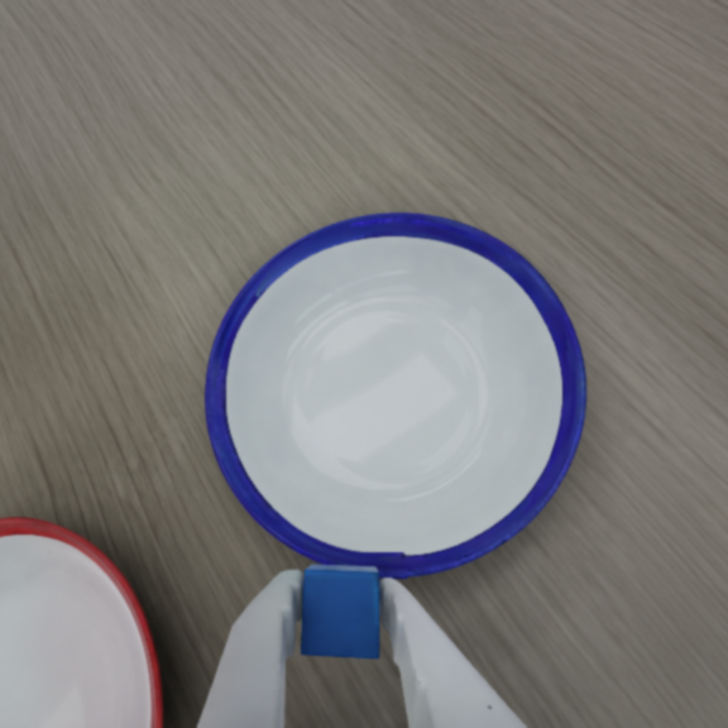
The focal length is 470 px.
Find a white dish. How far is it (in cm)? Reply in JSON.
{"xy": [434, 339], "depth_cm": 20.5}
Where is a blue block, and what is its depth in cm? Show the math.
Position in the image: (343, 618)
Opposite edges: (302, 609), (378, 612)
Size in pixels = √((378 − 302)² + (612 − 609)²) = 76 px
Actual size ≈ 1.9 cm
Distance = focal length × actual size ÷ size in pixels = 470 × 1.9 ÷ 76 = 11.8 cm
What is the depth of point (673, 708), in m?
0.16
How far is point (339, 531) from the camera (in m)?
0.17
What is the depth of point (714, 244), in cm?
20.4
